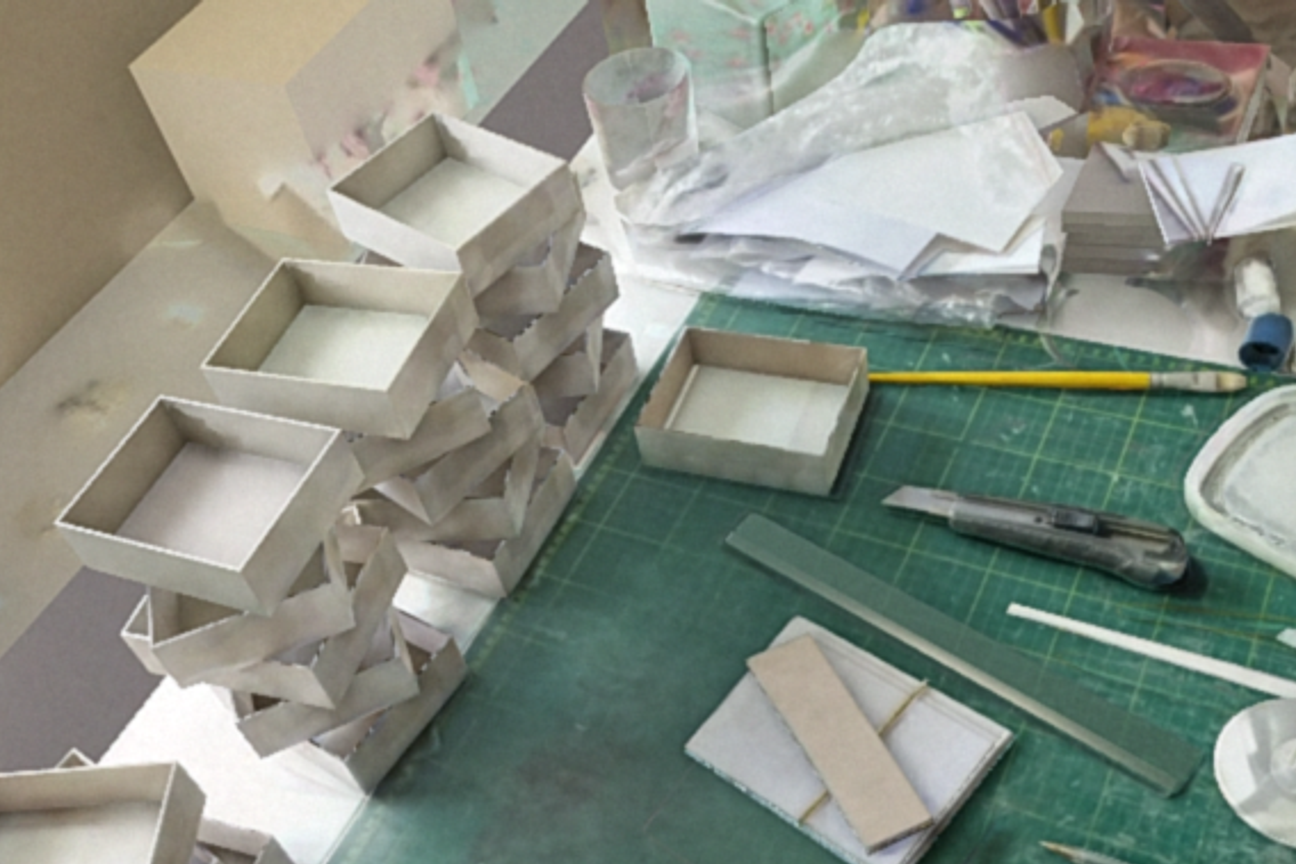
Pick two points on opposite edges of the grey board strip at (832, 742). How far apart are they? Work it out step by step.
Physical span ~ 4.2 cm
Edge pixels: (807, 759), (868, 720)
Span in the image = sqrt((868 - 807)**2 + (759 - 720)**2) = 72 px
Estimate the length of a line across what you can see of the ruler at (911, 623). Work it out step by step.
Physical span ~ 30.1 cm
Edge pixels: (734, 528), (1188, 772)
Span in the image = sqrt((1188 - 734)**2 + (772 - 528)**2) = 515 px
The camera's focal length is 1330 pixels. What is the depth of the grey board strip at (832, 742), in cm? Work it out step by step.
Depth = focal length * physical span / span in the image = 1330 * 4.2 / 72 = 77.6 cm
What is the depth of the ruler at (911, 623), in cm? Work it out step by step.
Depth = focal length * physical span / span in the image = 1330 * 30.1 / 515 = 77.7 cm
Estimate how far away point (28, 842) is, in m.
0.744
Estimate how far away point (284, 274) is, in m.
0.860
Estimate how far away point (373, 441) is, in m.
0.791
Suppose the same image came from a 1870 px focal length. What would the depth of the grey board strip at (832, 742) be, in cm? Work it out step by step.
Depth = focal length * physical span / span in the image = 1870 * 4.2 / 72 = 109.1 cm
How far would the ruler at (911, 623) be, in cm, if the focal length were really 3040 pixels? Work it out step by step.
Depth = focal length * physical span / span in the image = 3040 * 30.1 / 515 = 177.7 cm
